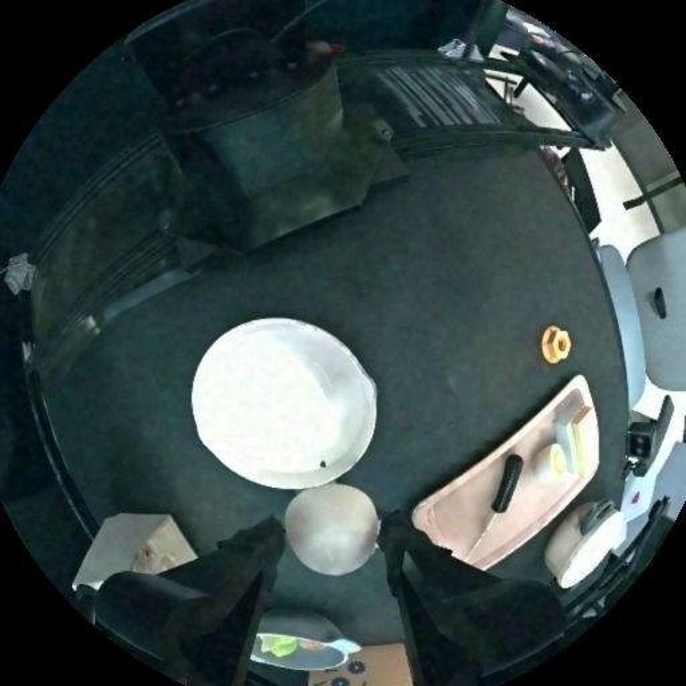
The arm's lateral step to align the jaws with the white pot at (x=559, y=543) is 10.2 in to the right.
The TCP, moving up or down in the tool frame to center on the orange toy nut, needs to go 3.0 in up.
Compared with the fingertips, the orange toy nut sits off to the side by 7.5 in to the right.
Projected onto the approach axis, the distance from the fingertips to the white pot at (x=559, y=543) comes to 3.3 in.
The in-plane displacement between the gripper axis and the white pan at (x=279, y=374) amounts to 1.5 in to the left and 2.3 in up.
The gap from the gripper tips to the toy knife at (x=504, y=500) is around 6.9 in.
